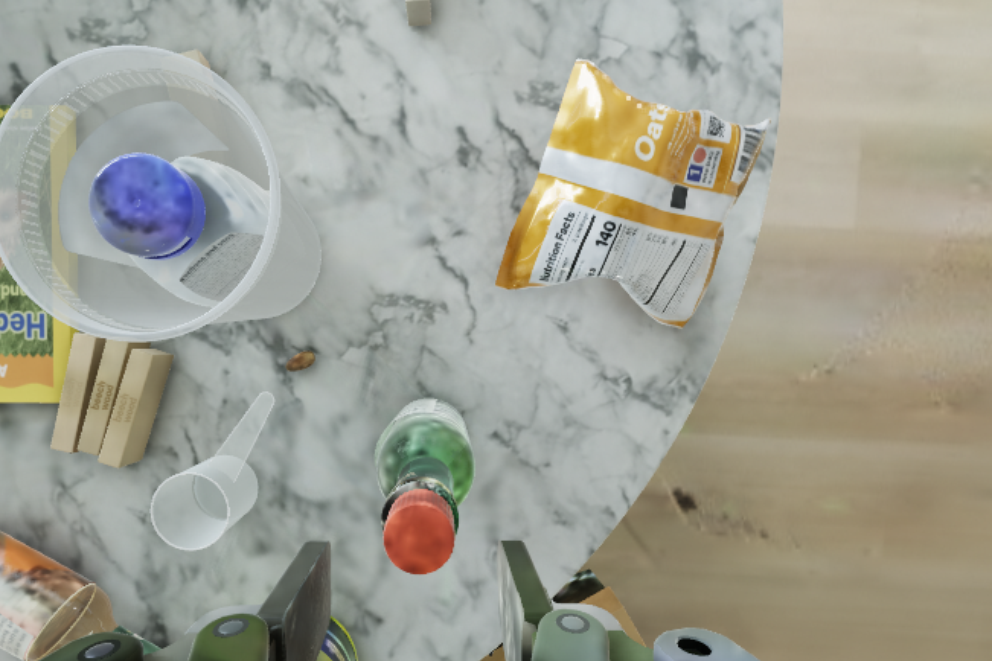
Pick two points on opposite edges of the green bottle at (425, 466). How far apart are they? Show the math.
Real size ≈ 4.7 cm
Endpoints: (376, 466), (475, 466)
Size in pixels = 475 − 376 = 99 px
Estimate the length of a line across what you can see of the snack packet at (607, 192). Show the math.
Real size ≈ 11.5 cm
Endpoints: (539, 169), (723, 233)
Size in pixels = √((723 − 539)² + (233 − 169)²) = 195 px
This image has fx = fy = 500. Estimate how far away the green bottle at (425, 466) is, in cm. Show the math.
Depth = focal length × real size / size in pixels = 500 × 4.7 / 99 = 23.7 cm
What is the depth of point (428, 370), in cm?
33.7
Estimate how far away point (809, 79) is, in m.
1.063
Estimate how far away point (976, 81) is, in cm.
106.2
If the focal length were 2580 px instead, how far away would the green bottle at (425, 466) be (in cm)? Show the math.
Depth = focal length × real size / size in pixels = 2580 × 4.7 / 99 = 122.5 cm
